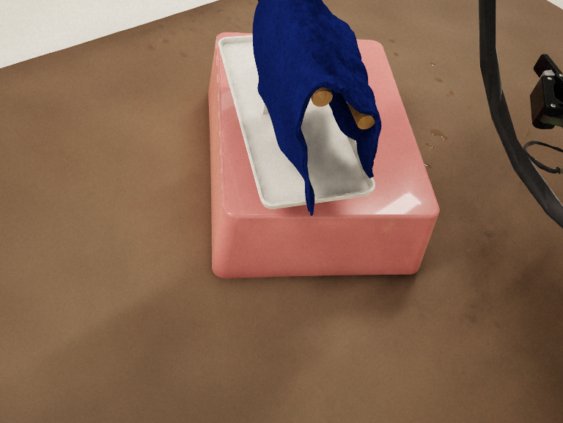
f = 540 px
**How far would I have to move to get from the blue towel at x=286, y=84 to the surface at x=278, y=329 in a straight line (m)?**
0.266

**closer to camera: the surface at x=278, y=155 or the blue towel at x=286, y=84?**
blue towel at x=286, y=84

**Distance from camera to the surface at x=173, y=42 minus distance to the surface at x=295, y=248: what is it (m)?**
0.276

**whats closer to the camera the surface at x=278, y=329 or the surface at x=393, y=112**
surface at x=278, y=329

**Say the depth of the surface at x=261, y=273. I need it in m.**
0.595

